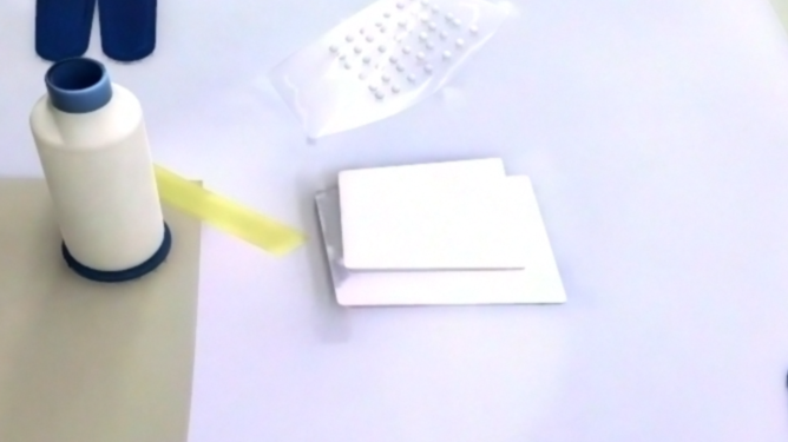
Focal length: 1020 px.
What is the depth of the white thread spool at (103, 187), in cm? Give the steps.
True span: about 11.8 cm
Edges: (70, 57), (127, 280)
Apparent span = sqrt((127 - 70)^2 + (280 - 57)^2) = 230 px
Depth = focal length * true span / apparent span = 1020 * 11.8 / 230 = 52.3 cm
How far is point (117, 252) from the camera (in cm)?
53.1
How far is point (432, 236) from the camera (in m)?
0.58
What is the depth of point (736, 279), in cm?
58.3
